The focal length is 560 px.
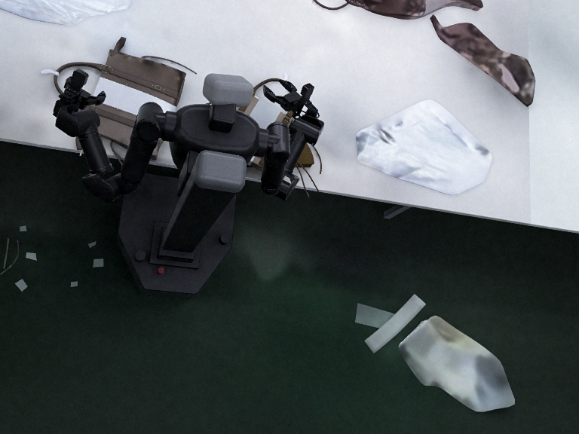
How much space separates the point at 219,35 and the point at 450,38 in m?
1.324

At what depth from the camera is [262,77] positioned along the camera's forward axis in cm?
273.2

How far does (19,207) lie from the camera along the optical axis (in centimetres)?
291.6

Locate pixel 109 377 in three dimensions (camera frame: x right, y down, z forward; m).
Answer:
(-0.916, 0.816, 2.839)

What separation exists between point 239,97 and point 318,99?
1018 millimetres

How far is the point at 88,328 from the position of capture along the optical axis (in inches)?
112.91

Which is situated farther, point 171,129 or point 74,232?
point 74,232

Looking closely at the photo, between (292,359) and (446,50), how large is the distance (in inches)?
76.92

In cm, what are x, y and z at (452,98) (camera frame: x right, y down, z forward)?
(89.8, -65.3, 306.8)

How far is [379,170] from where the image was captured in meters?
2.796

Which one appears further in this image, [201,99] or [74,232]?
[74,232]

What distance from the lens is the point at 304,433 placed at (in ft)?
10.068

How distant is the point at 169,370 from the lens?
2936 mm

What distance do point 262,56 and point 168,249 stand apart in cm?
105.2

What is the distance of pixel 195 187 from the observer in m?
1.786

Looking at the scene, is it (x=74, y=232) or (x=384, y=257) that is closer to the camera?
(x=74, y=232)

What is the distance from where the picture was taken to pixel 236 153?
6.287ft
